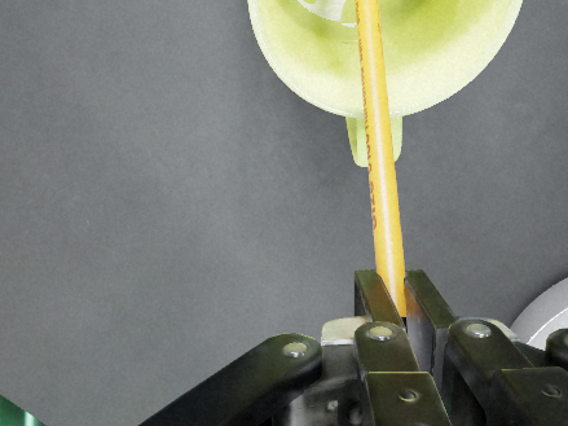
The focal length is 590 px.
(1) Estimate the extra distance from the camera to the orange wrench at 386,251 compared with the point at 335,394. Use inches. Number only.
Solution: 1.8
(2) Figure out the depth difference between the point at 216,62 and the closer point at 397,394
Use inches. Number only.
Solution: 7.7
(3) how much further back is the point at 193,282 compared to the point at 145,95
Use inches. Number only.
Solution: 2.6
